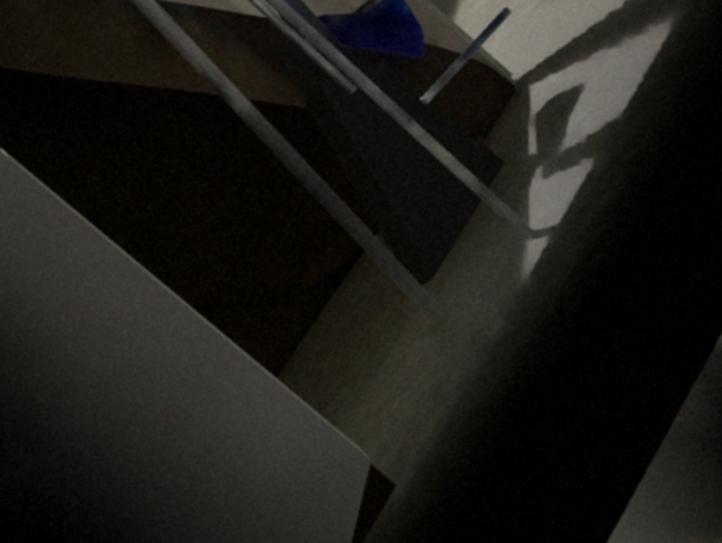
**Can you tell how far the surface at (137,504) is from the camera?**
210 centimetres.

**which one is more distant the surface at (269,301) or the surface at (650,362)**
The surface at (269,301).

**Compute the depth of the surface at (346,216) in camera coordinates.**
245 centimetres.

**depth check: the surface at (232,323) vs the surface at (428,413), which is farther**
The surface at (232,323).

